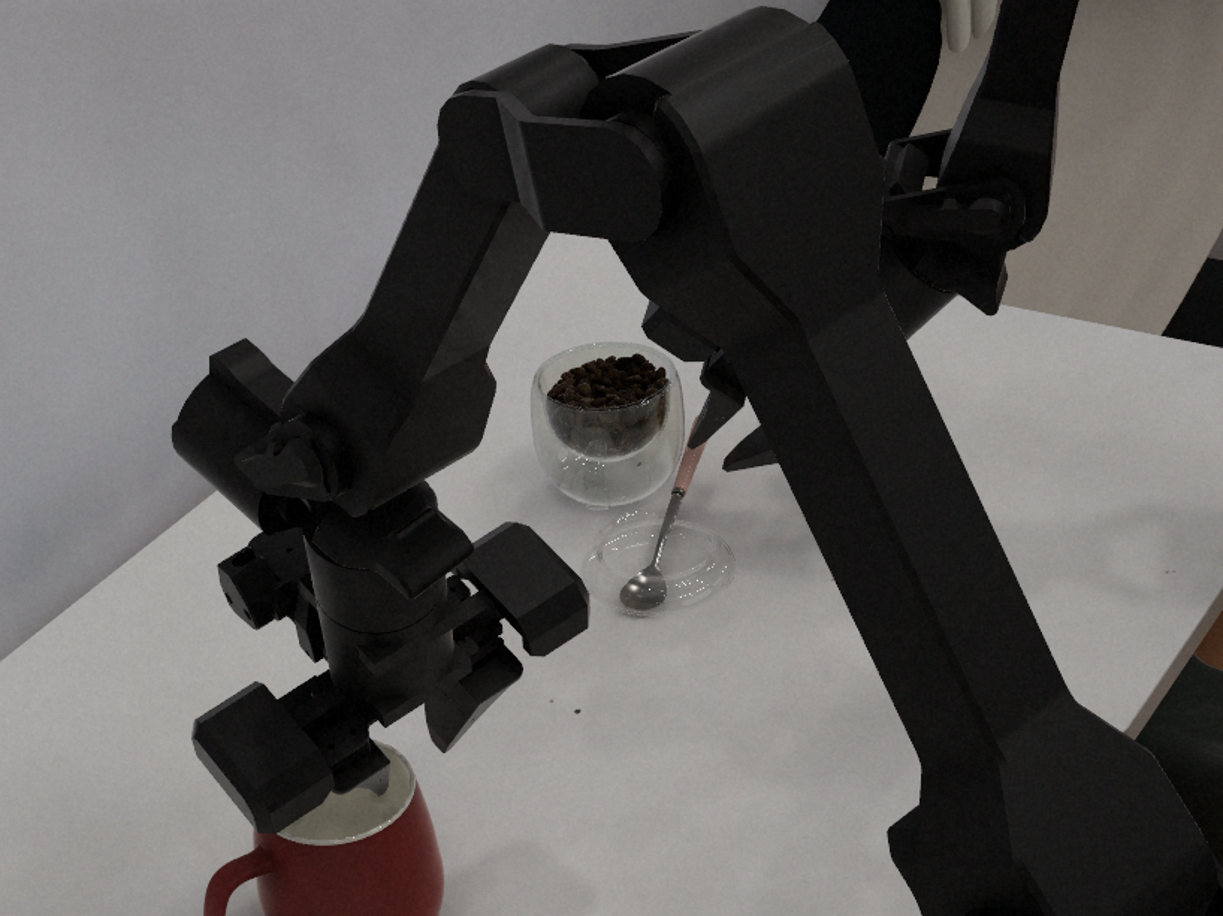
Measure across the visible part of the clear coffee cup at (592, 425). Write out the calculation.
Actual size ≈ 9.3 cm
Edge pixels: (532, 425), (684, 425)
Size in the image = 684 − 532 = 152 px
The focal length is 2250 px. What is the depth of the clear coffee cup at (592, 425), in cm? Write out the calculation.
Distance from the camera = focal length × actual size ÷ size in the image = 2250 × 9.3 ÷ 152 = 137.7 cm
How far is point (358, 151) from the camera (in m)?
1.547
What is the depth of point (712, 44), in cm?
65.2
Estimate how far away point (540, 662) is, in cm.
129.5
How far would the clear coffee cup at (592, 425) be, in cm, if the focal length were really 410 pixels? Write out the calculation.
Distance from the camera = focal length × actual size ÷ size in the image = 410 × 9.3 ÷ 152 = 25.1 cm
